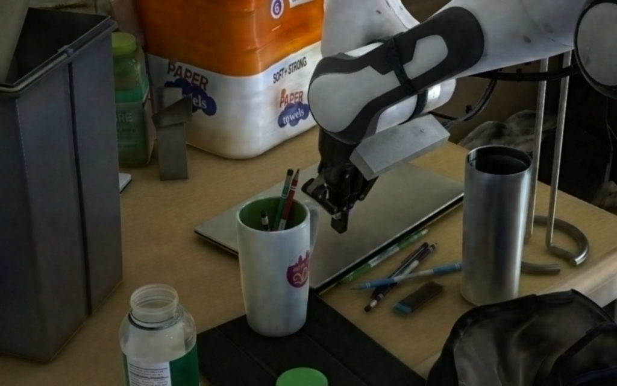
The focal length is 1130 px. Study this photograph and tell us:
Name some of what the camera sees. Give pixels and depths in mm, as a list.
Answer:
- steel tumbler (492, 243): 1370 mm
- jar (162, 359): 1151 mm
- metal loop stand (557, 223): 1580 mm
- white mug (275, 257): 1288 mm
- small carton (172, 154): 1707 mm

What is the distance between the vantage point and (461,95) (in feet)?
7.61

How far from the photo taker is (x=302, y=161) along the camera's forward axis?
1776mm

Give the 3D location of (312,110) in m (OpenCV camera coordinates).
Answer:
(0.004, -0.091, 1.250)

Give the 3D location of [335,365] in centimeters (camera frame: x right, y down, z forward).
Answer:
(3.2, 19.8, 130.4)

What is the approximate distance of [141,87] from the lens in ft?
5.64

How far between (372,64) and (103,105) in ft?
1.15

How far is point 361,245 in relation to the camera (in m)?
1.52

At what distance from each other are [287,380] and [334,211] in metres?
0.28

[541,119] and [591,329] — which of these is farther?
[541,119]

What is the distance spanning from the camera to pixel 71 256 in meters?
1.33

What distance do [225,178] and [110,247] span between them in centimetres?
33.7

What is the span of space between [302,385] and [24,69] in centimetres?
51.6

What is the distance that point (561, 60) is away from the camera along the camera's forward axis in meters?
2.47

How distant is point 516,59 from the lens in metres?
1.10

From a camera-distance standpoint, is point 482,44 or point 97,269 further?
point 97,269

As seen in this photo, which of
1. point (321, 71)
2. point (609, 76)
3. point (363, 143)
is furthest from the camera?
point (363, 143)

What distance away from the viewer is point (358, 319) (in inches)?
55.24
